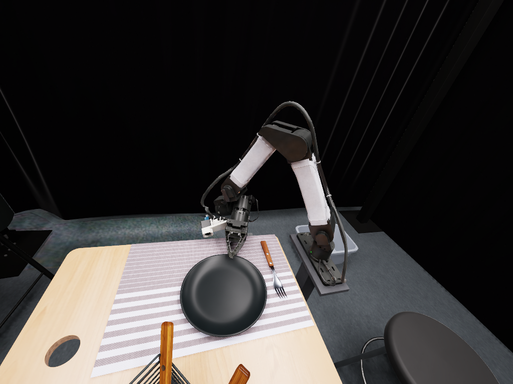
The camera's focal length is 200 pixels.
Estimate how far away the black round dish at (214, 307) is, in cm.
47.5
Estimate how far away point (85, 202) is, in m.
1.208
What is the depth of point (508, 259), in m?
1.169
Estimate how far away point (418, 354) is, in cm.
68.2
